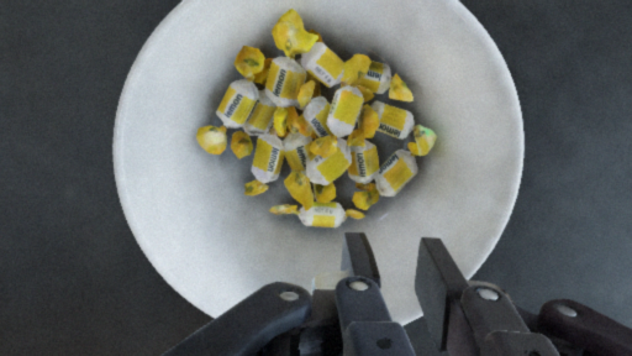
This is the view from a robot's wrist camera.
Are the camera and the surface at column 343, row 302 separated by more than 0.045 meters? (yes/no) -> Yes
How much further from the camera does the surface at column 148, row 267 appear to be than the sweet at column 352, row 97 (m)? Roughly is fine. -> 0.06
Order the surface at column 57, row 115 and the surface at column 537, row 338 by distance to the camera: which is closest? -> surface at column 537, row 338
how far away is the surface at column 214, row 129 from the camera in this shot
Use m. Roughly is fine. -> 0.23
